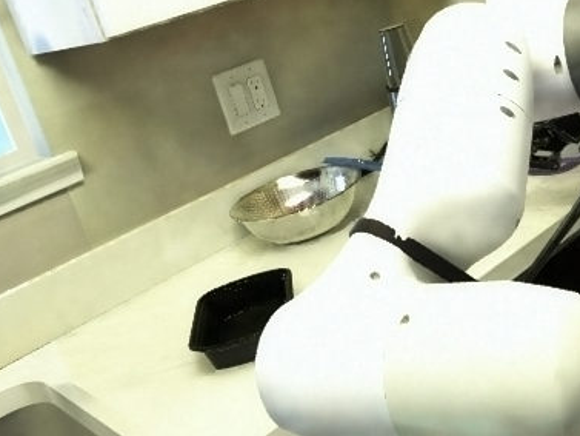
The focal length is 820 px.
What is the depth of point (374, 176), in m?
1.812
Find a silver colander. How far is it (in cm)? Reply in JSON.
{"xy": [271, 210], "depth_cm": 165.9}
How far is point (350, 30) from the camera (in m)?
1.852
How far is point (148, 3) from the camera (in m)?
1.178
